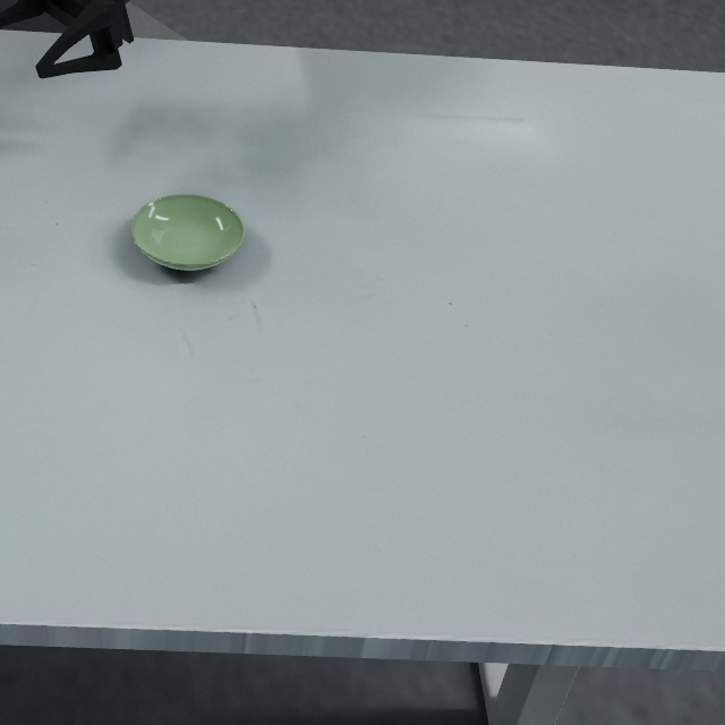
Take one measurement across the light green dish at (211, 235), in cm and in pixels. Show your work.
Actual size ≈ 10.1 cm
Edges: (130, 232), (244, 232)
Apparent size = 244 − 130 = 114 px
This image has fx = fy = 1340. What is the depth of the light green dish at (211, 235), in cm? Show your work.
Distance from the camera = focal length × actual size / apparent size = 1340 × 10.1 / 114 = 118.7 cm
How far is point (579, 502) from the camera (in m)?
1.010
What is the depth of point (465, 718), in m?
1.785
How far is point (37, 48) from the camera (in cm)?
141.7
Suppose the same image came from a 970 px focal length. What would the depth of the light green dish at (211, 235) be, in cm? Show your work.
Distance from the camera = focal length × actual size / apparent size = 970 × 10.1 / 114 = 85.9 cm
